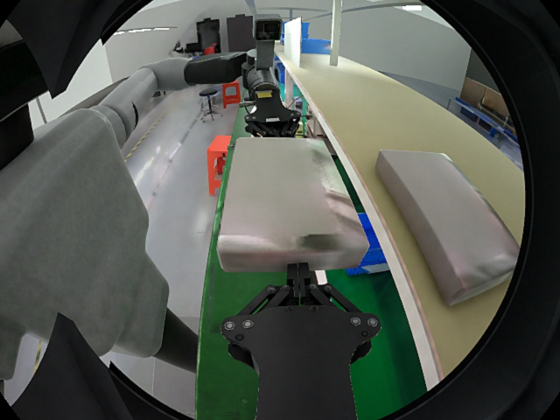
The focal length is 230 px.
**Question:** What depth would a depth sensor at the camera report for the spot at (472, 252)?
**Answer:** 14.7 cm

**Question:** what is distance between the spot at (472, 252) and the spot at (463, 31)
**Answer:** 21.3 cm

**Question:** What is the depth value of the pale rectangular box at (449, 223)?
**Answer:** 17.2 cm

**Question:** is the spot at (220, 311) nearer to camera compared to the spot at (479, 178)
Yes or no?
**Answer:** no

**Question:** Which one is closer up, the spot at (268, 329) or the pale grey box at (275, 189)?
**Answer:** the spot at (268, 329)

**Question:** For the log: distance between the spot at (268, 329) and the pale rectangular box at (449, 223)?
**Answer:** 18.0 cm

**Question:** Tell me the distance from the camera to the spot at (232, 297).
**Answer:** 56.9 cm

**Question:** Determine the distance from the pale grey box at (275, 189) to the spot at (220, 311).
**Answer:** 45.1 cm

